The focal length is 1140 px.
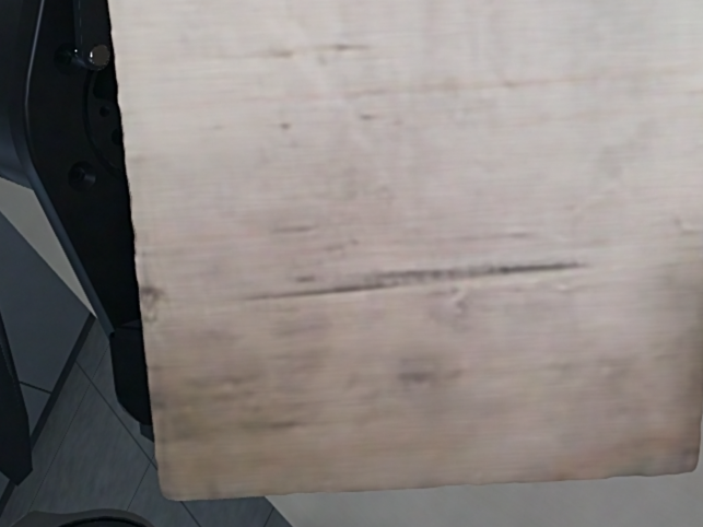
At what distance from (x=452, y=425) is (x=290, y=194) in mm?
42

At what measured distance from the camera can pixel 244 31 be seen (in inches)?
5.67

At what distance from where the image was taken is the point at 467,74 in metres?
0.15

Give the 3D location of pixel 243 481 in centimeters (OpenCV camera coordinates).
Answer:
(-1.6, 3.2, 16.6)

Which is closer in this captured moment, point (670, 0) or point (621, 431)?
point (670, 0)

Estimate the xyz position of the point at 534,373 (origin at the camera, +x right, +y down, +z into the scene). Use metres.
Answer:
(0.026, 0.016, 0.162)

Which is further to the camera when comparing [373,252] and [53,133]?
[53,133]

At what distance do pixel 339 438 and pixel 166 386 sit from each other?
0.03 m

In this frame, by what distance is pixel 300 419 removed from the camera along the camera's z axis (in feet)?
0.53

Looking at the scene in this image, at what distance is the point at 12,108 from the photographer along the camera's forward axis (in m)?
0.23

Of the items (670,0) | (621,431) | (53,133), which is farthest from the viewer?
(53,133)

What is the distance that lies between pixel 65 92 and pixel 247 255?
0.10 metres

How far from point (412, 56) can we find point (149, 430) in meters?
0.15

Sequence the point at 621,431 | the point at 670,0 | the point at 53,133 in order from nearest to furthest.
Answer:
the point at 670,0
the point at 621,431
the point at 53,133

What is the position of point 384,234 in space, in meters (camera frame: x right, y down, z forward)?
(0.004, -0.004, 0.154)

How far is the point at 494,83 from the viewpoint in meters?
0.15

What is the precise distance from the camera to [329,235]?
15.4cm

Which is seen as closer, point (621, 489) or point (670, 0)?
point (670, 0)

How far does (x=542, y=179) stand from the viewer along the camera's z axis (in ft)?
0.50

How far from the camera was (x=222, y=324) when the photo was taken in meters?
0.16

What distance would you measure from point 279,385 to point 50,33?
108mm

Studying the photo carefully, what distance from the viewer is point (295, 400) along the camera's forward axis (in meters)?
0.16

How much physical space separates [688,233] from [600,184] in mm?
14
